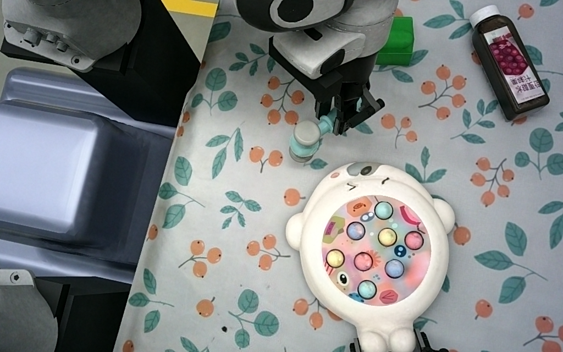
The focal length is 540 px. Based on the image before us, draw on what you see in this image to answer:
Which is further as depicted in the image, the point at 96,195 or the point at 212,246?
the point at 96,195

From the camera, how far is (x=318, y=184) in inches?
31.24

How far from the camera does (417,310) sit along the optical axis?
70.8 centimetres

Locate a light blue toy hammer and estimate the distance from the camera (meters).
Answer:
[308, 130], 0.694 meters

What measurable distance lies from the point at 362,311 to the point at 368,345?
0.142 feet

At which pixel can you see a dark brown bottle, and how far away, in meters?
(503, 54), 0.756 meters

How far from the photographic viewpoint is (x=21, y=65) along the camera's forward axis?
5.616 feet

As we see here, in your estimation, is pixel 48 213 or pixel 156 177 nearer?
pixel 48 213

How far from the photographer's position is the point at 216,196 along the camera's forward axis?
0.805 m

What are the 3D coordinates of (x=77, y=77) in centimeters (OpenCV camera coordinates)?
(-48.4, -23.3, 128.1)

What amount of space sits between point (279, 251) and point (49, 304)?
13.35 inches

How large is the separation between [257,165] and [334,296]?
22.4cm

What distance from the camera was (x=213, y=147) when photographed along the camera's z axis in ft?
2.687

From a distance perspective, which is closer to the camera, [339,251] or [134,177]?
[339,251]

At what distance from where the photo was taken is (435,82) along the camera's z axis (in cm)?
80.5

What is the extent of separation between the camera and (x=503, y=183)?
0.768 meters

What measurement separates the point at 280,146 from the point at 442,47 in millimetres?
288

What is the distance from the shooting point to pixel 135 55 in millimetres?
861

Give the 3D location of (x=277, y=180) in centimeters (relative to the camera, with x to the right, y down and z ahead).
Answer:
(-0.5, 0.7, 80.0)
